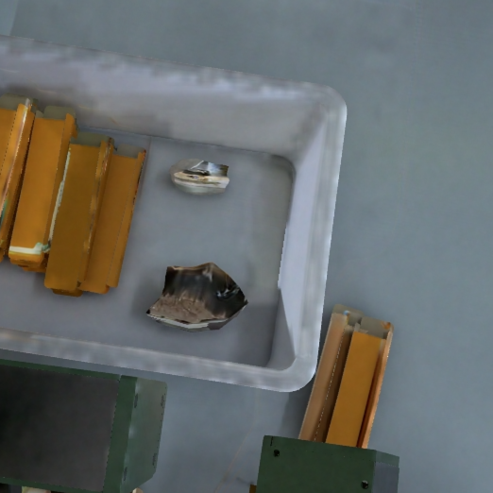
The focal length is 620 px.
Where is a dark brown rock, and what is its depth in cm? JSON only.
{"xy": [192, 291], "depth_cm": 46.2}
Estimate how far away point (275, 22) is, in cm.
59.5
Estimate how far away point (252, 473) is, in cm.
49.3
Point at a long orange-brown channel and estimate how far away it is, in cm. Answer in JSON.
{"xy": [365, 356], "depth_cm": 47.6}
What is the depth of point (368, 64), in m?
0.585
